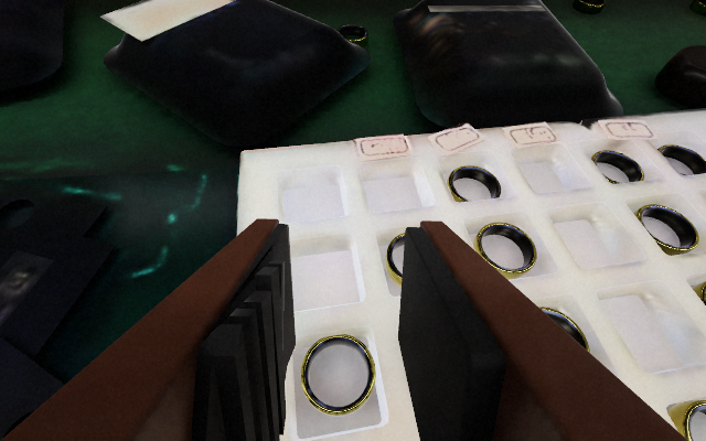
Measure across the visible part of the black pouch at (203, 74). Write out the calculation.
Actual span ≈ 14.4 cm
Edges: (116, 74), (359, 74)
Apparent span = 359 − 116 = 243 px
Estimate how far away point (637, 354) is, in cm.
11.5
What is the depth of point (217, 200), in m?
0.155
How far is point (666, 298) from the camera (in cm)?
11.7
